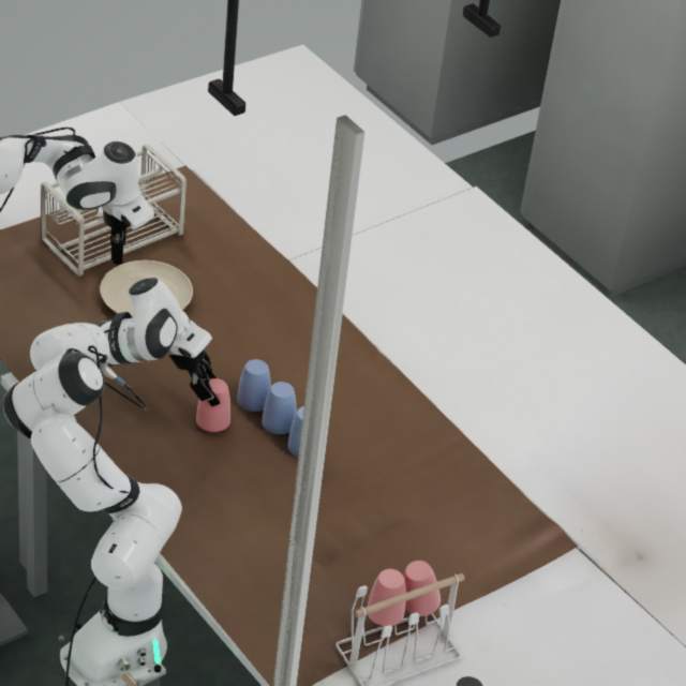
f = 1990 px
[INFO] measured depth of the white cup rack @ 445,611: 4.0 m
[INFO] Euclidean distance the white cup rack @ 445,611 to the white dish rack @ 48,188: 1.6 m
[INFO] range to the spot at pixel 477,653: 4.1 m
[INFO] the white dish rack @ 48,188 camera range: 4.8 m
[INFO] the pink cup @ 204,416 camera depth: 4.5 m
